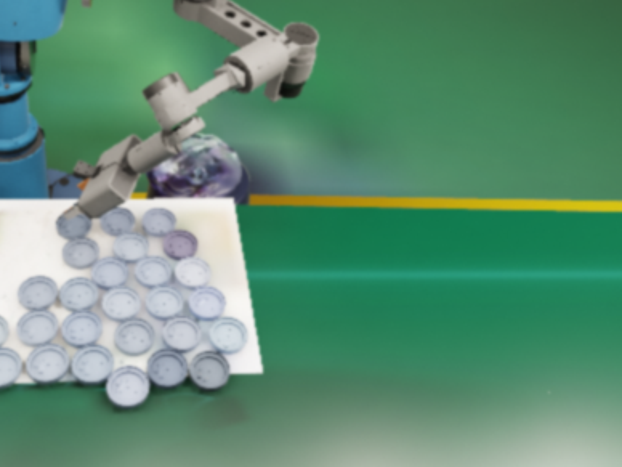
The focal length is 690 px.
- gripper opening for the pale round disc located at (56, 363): 6 cm
